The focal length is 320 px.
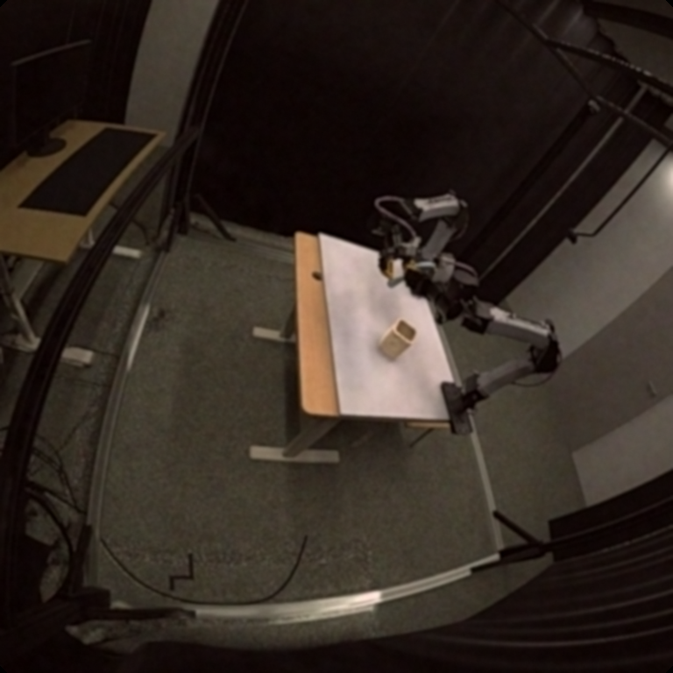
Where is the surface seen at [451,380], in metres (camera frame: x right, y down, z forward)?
(0.428, 0.164, 1.146)

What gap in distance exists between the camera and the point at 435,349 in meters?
1.211

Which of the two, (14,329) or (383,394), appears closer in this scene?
(383,394)

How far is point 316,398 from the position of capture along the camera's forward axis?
2.892ft

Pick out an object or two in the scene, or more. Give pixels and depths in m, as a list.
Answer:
- beige square cup (393,349): 1.036 m

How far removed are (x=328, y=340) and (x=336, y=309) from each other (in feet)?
0.417

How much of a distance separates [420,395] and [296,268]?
625mm

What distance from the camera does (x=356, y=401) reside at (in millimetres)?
908

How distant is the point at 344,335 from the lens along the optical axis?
1043 millimetres

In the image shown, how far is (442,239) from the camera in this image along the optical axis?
117.6cm

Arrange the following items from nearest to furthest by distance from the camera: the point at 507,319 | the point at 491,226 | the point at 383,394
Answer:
1. the point at 507,319
2. the point at 383,394
3. the point at 491,226

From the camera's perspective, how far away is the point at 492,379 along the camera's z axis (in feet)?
2.914

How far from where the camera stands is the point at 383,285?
1.308 meters

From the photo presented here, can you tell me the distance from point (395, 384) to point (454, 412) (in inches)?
9.00

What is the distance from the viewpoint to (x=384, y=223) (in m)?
0.955

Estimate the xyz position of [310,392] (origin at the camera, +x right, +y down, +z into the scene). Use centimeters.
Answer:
(-7.1, 15.3, 88.5)

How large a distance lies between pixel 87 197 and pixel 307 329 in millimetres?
891
